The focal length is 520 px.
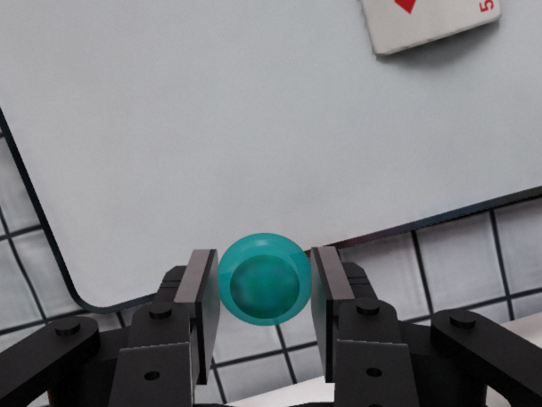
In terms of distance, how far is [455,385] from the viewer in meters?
0.104

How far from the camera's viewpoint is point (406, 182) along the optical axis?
24.0cm

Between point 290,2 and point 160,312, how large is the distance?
158 mm

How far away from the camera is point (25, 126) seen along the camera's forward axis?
0.233 meters

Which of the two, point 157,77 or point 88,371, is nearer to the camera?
point 88,371

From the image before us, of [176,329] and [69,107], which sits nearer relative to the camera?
[176,329]

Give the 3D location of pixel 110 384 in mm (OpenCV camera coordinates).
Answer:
(-33, 37, 106)

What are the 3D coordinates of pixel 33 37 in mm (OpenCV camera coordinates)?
(-104, -72, 223)

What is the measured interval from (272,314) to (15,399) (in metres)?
0.080

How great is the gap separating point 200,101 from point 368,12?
81 mm

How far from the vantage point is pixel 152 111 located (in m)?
0.231

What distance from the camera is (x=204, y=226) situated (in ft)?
0.804

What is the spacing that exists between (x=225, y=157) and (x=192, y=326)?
13.0cm

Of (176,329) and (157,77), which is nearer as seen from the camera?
(176,329)

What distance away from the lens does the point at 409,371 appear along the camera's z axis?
0.271 feet

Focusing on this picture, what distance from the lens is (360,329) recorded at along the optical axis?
105 millimetres

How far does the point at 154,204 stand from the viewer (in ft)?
0.795
